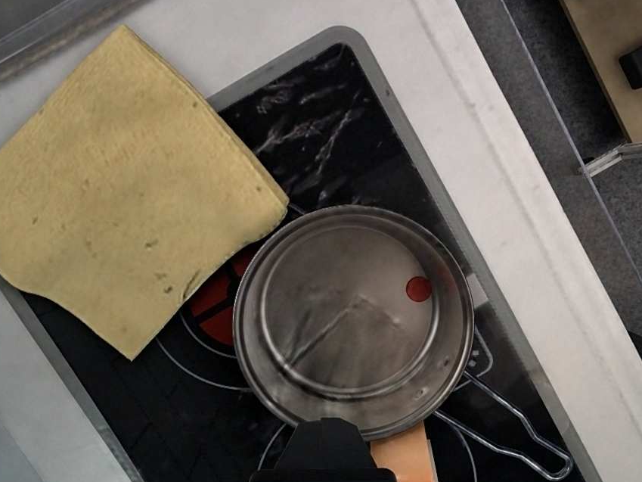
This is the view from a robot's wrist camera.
Question: how far apart the yellow towel at (93, 185) and the spot at pixel (572, 243)
I need it in millimetres.
Answer: 218 mm

Question: At what distance from the camera does the silver metal pan at (355, 307) appear, in millimetres?
Answer: 214 mm

Question: Distance of the yellow towel at (93, 185) from camera < 300 mm?
Answer: yes

Question: how far is the spot at pixel (201, 344) from the silver metal pan at (355, 307) in real life
I need it in millimetres.
Answer: 72 mm

Question: Tell me the distance from the viewpoint to the spot at pixel (596, 349). I need it in millimetres.
Answer: 223 mm

